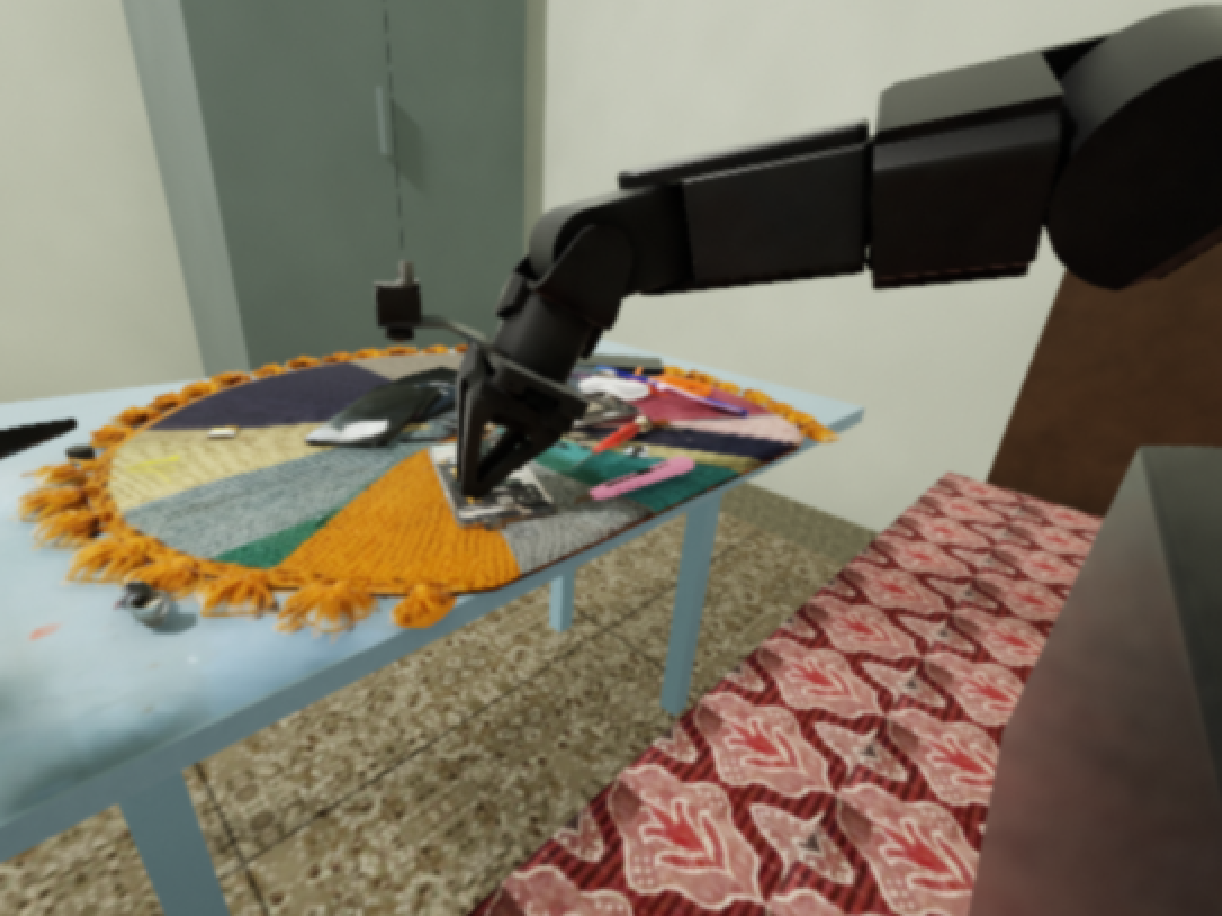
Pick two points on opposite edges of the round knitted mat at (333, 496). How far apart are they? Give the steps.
Actual size: about 65.1 cm
Edges: (29, 548), (812, 415)
Size in the image = sqrt((812 - 29)^2 + (548 - 415)^2) = 794 px
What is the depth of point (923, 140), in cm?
28.0
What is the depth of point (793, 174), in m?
0.32
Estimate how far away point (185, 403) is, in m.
0.56
